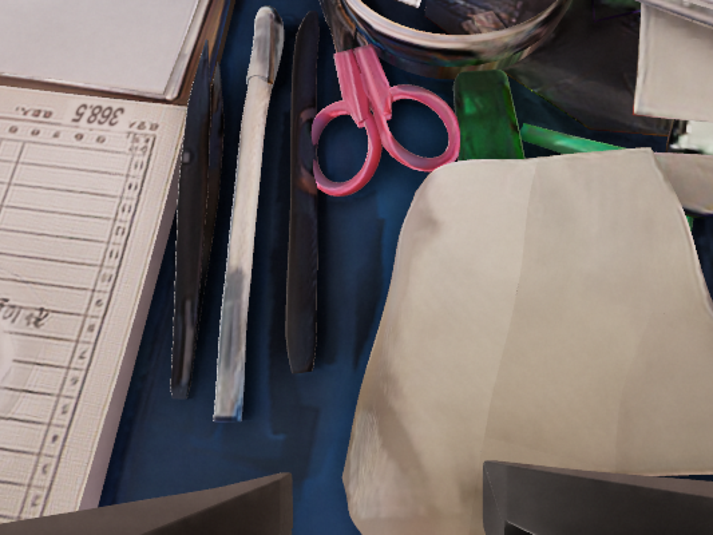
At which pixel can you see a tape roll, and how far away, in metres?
(385, 42), 0.166 metres

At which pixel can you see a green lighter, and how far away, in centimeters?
[475,103], 15.9 centimeters

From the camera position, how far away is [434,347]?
0.139 metres

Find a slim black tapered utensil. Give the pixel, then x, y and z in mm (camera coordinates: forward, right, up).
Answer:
(195, 167), at (150, -52, 32)

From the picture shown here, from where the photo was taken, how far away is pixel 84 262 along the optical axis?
0.484ft

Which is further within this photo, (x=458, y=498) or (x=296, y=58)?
(x=296, y=58)

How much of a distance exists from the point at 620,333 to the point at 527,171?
57 millimetres

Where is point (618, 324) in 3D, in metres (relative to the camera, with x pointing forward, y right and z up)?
(0.138, 0.078, -0.017)

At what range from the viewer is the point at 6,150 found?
158mm

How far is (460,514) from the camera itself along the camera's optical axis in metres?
0.129

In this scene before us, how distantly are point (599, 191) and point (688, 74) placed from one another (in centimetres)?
3.8

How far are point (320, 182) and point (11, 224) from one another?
0.101 m

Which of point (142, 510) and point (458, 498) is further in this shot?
point (458, 498)

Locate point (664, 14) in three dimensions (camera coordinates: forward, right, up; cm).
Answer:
(13.1, 8.7, 7.1)

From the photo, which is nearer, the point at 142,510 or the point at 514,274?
the point at 142,510

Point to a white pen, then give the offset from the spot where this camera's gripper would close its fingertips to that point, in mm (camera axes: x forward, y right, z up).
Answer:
[250,171], offset (53, -42, 82)

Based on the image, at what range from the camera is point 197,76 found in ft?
0.513

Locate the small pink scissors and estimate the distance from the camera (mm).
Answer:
(351, 54), 169 mm

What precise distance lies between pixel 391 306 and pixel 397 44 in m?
0.093

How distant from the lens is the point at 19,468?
0.128m

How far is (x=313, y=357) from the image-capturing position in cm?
14.1

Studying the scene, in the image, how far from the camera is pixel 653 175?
135mm

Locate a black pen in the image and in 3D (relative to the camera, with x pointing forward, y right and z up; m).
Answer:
(301, 253), at (0.148, -0.017, 0.004)
